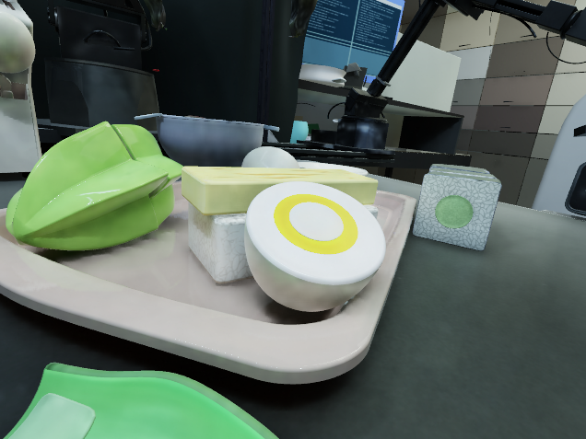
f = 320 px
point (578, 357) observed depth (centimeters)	9
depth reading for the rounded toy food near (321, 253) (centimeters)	8
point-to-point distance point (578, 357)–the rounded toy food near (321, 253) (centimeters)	8
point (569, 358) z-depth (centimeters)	9
